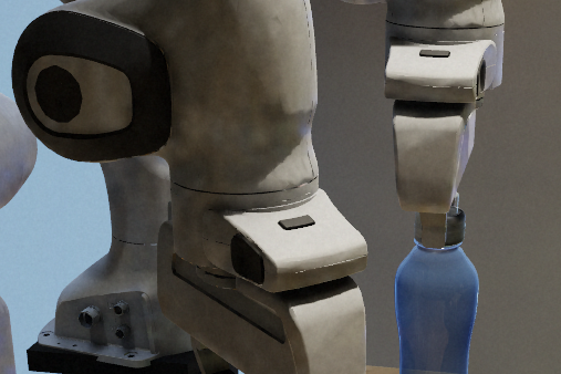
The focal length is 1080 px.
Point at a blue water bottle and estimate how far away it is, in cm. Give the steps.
Pixel: (430, 299)
Edge pixels: (399, 358), (469, 361)
Span in pixels = sqrt((469 - 399)^2 + (361 - 358)^2) = 70 px
Real span ≈ 5.7 cm
Depth = focal length * real span / span in pixels = 1080 * 5.7 / 70 = 87.9 cm
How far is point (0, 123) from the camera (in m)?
0.856
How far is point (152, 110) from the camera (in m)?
0.598
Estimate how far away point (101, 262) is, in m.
1.310
